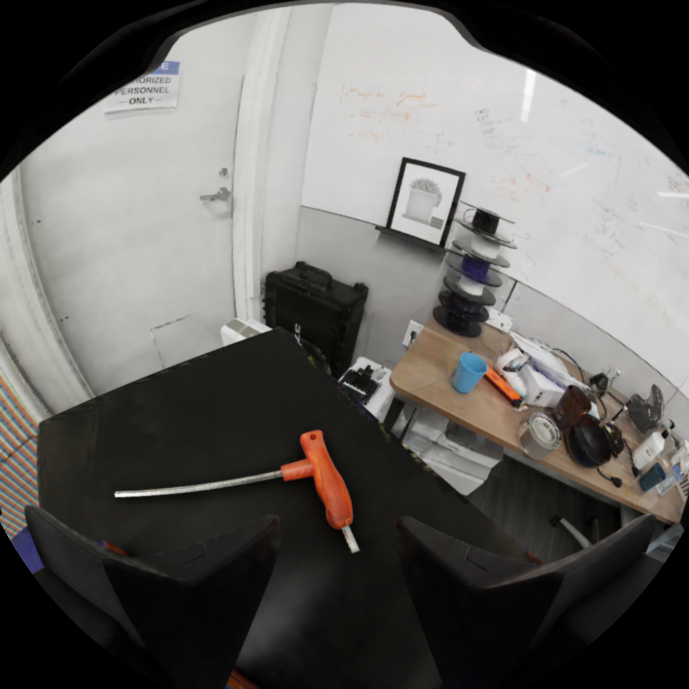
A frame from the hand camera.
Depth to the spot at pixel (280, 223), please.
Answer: The depth is 1.21 metres.
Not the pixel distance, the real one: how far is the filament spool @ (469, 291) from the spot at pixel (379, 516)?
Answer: About 0.79 metres.
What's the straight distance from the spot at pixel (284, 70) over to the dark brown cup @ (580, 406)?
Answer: About 1.58 metres apart.
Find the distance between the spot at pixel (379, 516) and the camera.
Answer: 0.16 metres from the camera.
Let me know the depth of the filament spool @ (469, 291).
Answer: It's 0.79 metres away.
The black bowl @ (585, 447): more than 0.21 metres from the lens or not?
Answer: yes
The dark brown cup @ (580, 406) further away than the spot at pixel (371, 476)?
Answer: yes
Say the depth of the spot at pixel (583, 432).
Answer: I'd estimate 0.53 metres.
